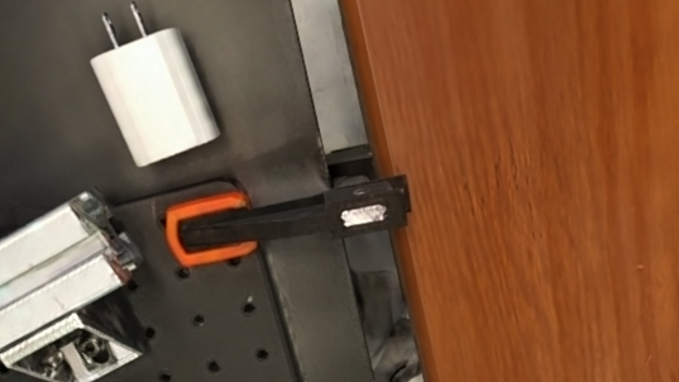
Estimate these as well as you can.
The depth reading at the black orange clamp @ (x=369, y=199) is 26 cm.
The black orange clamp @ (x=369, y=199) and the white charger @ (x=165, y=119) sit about 9 cm from each other.
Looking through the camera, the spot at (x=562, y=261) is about 30 cm away.
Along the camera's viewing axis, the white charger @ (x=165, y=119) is 27 cm out.
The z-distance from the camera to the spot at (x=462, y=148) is 29 cm.
